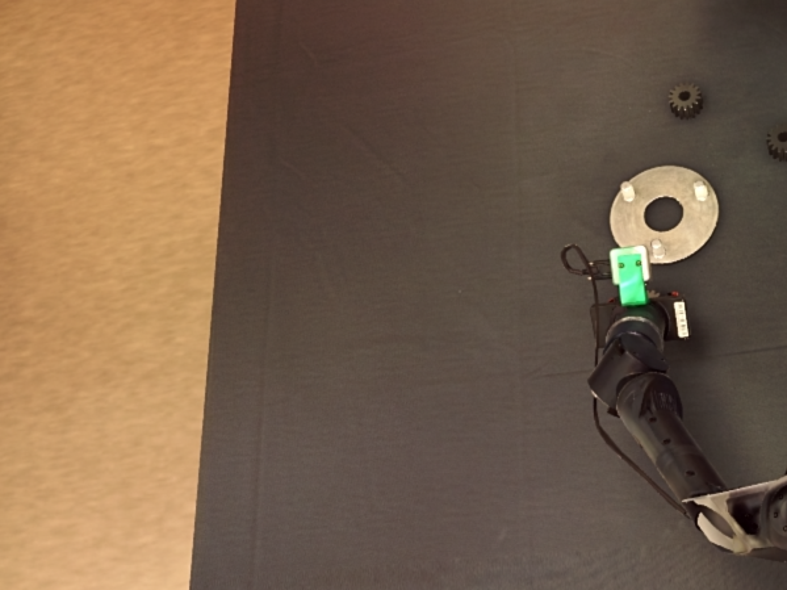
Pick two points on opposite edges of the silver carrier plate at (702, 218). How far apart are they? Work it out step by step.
Physical span ≈ 13.9 cm
Opposite edges: (609, 215), (718, 215)
Span in pixels = 718 - 609 = 109 px
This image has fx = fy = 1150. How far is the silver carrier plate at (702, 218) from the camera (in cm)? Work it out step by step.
Depth = focal length × physical span / span in pixels = 1150 × 13.9 / 109 = 146.7 cm
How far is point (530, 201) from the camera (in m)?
1.525
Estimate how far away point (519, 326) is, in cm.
146.6
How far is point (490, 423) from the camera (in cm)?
143.2
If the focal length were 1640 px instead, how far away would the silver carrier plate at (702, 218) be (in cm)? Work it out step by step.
Depth = focal length × physical span / span in pixels = 1640 × 13.9 / 109 = 209.1 cm
